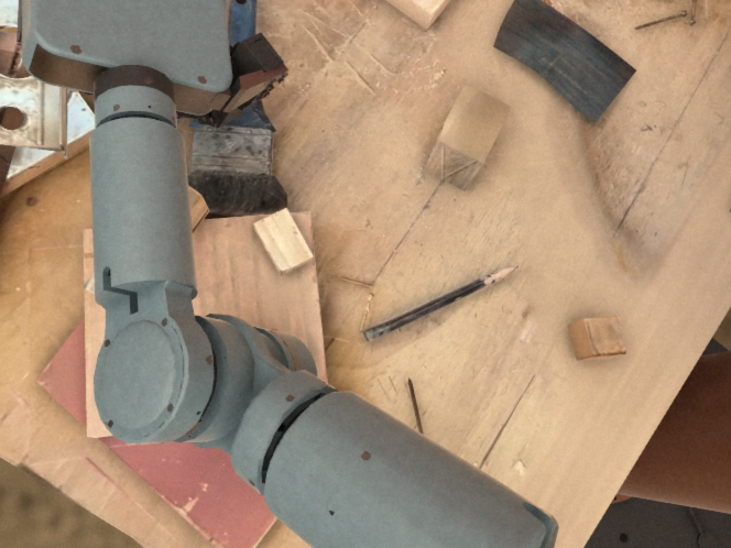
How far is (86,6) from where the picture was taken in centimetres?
33.0

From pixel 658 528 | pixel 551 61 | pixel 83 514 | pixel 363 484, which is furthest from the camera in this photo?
pixel 83 514

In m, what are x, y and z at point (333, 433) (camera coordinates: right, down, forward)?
(-0.014, 0.066, 0.266)

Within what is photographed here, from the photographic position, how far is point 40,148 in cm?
41.2

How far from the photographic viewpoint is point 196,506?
0.402 m

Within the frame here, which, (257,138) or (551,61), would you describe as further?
(551,61)

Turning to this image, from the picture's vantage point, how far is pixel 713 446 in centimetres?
56.5

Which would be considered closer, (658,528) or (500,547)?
(500,547)

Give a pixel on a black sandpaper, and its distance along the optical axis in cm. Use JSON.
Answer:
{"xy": [593, 74], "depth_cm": 53.0}

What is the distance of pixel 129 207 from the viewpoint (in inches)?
11.79

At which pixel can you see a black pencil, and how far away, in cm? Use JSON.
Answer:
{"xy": [435, 305], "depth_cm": 46.0}

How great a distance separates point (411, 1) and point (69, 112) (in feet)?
0.896

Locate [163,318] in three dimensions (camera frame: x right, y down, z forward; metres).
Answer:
(-0.092, 0.020, 0.290)

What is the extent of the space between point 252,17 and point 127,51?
0.180 meters

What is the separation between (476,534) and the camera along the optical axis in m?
0.229

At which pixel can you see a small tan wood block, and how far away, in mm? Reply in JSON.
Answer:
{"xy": [454, 150], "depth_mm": 464}

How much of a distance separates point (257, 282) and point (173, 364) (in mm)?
146

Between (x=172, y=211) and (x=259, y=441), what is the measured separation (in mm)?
118

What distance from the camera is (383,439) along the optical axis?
0.263 metres

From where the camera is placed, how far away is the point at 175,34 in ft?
1.175
